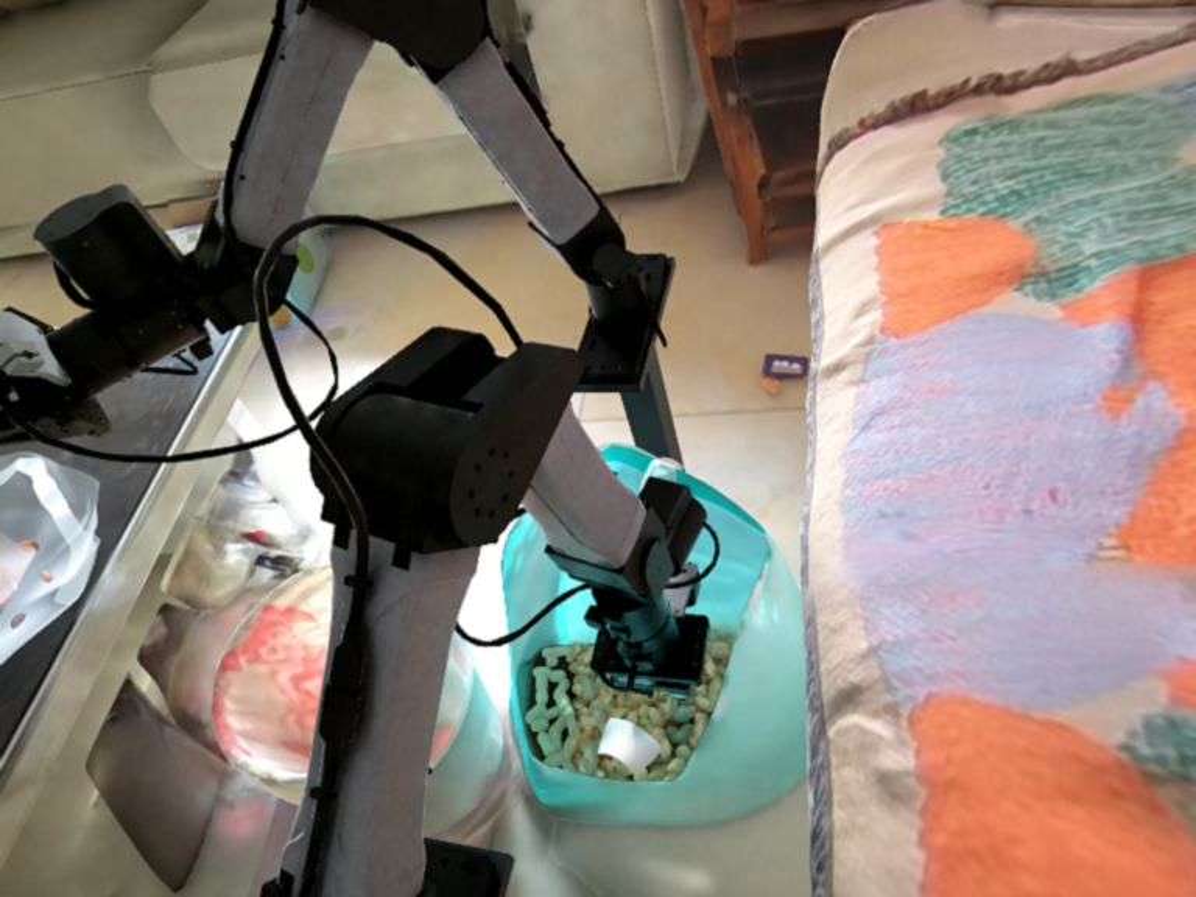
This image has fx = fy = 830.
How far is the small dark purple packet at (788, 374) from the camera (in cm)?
126.3
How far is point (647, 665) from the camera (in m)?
0.716
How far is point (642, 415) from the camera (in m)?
1.007
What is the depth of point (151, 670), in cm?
88.6
